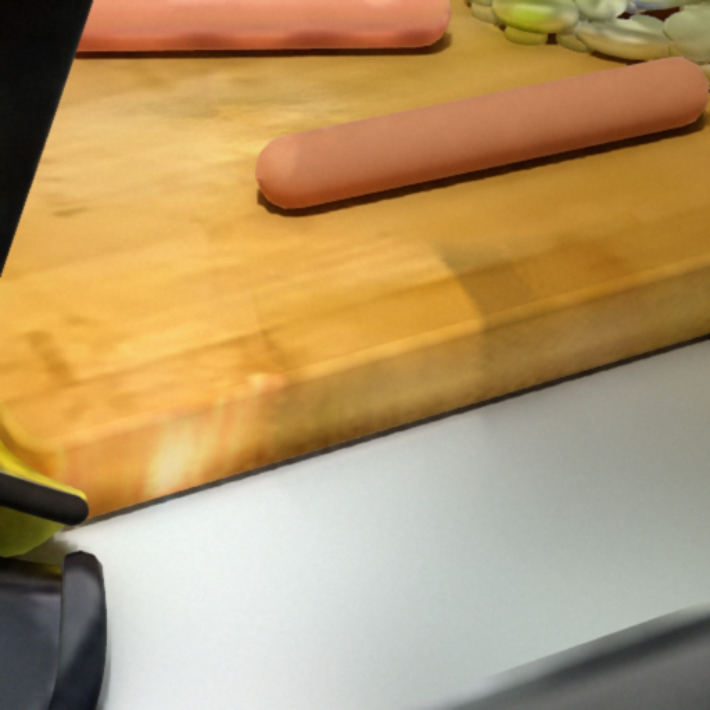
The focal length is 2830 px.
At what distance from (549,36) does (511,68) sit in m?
0.022

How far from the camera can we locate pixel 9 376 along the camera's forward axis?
64.0 centimetres

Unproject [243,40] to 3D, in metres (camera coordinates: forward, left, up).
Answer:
(0.759, 0.030, 0.084)

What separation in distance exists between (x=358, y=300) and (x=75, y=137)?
99 millimetres

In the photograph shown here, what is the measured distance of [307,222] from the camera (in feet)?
2.293

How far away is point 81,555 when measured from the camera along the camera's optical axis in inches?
23.74

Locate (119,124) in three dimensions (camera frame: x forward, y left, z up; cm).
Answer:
(73.2, 6.1, 6.0)

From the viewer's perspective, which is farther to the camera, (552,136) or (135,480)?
(552,136)

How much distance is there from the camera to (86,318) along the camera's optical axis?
0.660 m

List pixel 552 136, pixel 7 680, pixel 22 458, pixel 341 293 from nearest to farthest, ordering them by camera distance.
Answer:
pixel 7 680, pixel 22 458, pixel 341 293, pixel 552 136

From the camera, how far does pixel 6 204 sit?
0.095 meters

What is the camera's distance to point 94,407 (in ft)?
2.074

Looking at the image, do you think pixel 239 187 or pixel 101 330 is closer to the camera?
pixel 101 330

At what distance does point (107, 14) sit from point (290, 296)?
12.0 centimetres

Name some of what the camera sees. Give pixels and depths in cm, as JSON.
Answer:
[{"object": "pink sausage", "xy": [570, 118], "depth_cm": 72.2}]

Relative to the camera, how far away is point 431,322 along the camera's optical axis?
667mm

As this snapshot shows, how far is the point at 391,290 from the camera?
677 millimetres

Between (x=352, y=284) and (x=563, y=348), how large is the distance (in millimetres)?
54
